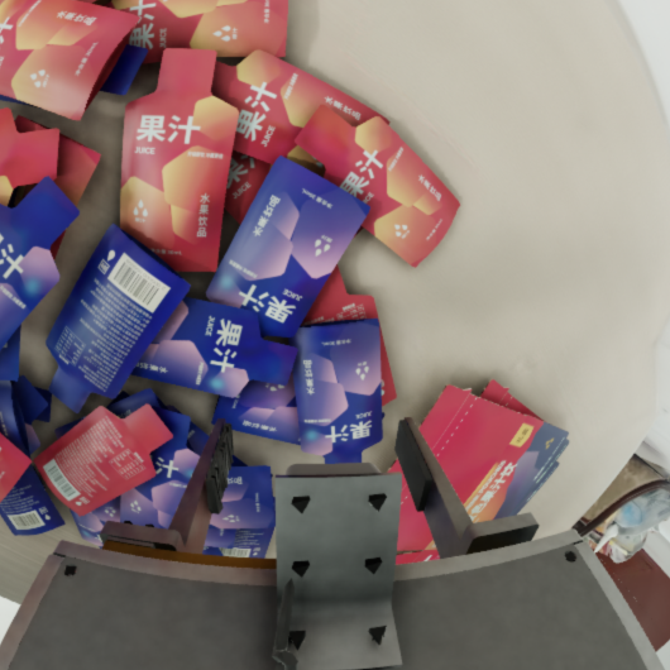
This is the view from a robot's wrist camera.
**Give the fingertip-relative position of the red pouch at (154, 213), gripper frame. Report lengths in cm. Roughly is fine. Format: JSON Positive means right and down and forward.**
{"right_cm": -9, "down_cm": -11, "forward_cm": 5}

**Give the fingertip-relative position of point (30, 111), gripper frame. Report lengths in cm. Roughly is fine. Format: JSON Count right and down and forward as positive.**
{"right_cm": -18, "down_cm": -19, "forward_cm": 4}

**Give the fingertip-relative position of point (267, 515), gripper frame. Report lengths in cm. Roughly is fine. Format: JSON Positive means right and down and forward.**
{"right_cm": -3, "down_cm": 12, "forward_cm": 6}

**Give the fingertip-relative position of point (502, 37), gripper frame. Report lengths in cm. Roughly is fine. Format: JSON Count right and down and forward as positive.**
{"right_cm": 17, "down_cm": -29, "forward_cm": 13}

